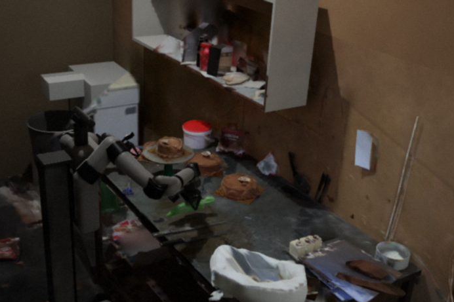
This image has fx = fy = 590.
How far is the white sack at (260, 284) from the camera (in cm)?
212.5
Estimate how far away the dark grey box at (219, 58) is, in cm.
336.1
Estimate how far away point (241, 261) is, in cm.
226.6
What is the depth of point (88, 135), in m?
2.75
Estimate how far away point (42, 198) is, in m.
2.57
